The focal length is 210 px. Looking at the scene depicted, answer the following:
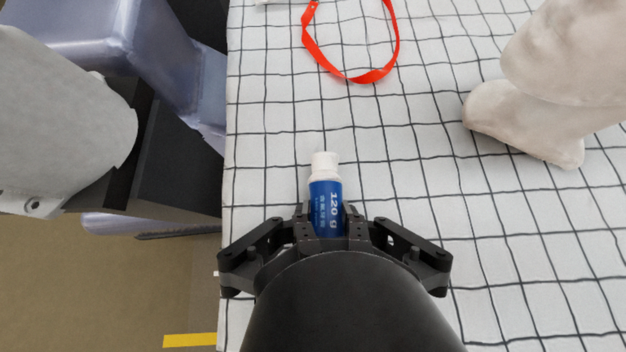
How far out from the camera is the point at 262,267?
0.350 feet

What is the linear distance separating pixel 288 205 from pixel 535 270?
10.63 inches

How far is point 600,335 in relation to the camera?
0.644 feet

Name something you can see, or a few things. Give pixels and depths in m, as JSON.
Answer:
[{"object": "red lanyard", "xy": [307, 15], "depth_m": 0.321}]

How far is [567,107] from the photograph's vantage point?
0.185 m

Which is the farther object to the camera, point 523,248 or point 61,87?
point 523,248

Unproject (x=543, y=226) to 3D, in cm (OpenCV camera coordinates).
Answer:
(25.5, 5.6, 22.8)

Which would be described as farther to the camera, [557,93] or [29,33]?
[29,33]

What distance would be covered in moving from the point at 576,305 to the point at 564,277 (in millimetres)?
26

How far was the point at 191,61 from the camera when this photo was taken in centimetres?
45.9

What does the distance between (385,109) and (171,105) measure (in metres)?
0.396

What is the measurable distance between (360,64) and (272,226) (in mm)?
263

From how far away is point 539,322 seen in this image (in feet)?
0.659

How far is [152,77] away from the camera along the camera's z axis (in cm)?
34.3

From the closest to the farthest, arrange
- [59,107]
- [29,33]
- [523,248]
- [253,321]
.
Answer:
[253,321]
[59,107]
[523,248]
[29,33]

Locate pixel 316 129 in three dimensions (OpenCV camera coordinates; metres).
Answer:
(0.005, -0.061, 0.266)

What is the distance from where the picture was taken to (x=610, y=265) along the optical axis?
0.705 feet

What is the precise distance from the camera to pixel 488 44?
0.991 feet
